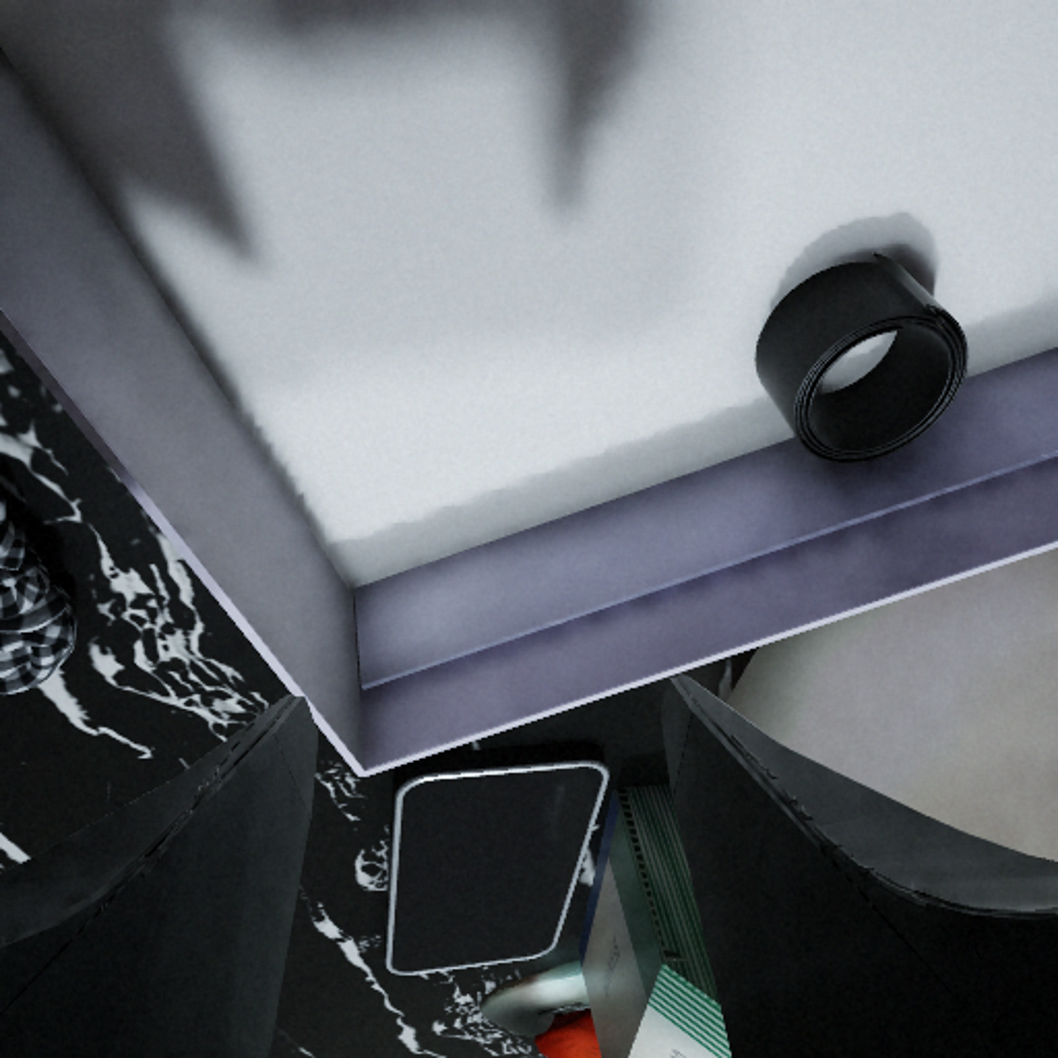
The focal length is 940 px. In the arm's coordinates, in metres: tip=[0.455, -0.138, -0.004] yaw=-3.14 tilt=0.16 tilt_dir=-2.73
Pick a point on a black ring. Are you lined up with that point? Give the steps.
Black ring: at (926, 339)
Where the gripper would land: (421, 356)
Offset right in the picture ≈ 0.114 m
Offset up in the picture ≈ -0.003 m
Picture right, in the arm's axes = (cos(yaw), sin(yaw)) = (cos(-3.14), sin(-3.14)) = (-1.000, -0.002)
Picture up, in the arm's axes = (-sin(yaw), cos(yaw)) = (0.002, -1.000)
Move = offset right * picture right + offset up * picture up = 0.114 * (-1.000, -0.002) + (-0.003) * (0.002, -1.000) = (-0.114, 0.003) m
Goal = tip + move = (0.455, -0.138) + (-0.114, 0.003) = (0.341, -0.135) m
Length of the move = sqrt((-0.114)^2 + 0.003^2) = 0.114 m
Lined up (within 0.02 m)? 0.114 >= 0.02, so no
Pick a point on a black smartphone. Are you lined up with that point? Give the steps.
Black smartphone: at (519, 860)
Where the gripper would land: (421, 356)
Offset right in the picture ≈ 0.015 m
Offset up in the picture ≈ -0.222 m
Picture right, in the arm's axes = (cos(yaw), sin(yaw)) = (cos(-3.14), sin(-3.14)) = (-1.000, -0.002)
Picture up, in the arm's axes = (-sin(yaw), cos(yaw)) = (0.002, -1.000)
Move = offset right * picture right + offset up * picture up = 0.015 * (-1.000, -0.002) + (-0.222) * (0.002, -1.000) = (-0.015, 0.222) m
Goal = tip + move = (0.455, -0.138) + (-0.015, 0.222) = (0.440, 0.084) m
Length of the move = sqrt((-0.015)^2 + 0.222^2) = 0.223 m
Lined up (within 0.02 m)? 0.223 >= 0.02, so no
